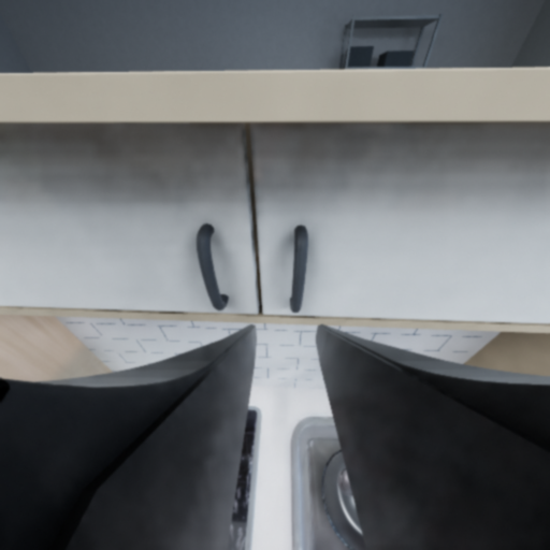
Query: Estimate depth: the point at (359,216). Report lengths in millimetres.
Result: I'd say 111mm.
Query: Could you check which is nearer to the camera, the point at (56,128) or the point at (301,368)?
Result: The closer one is the point at (56,128).
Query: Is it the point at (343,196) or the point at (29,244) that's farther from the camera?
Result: The point at (29,244) is the more distant one.
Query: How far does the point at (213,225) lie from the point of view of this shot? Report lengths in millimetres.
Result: Estimated at 119mm.
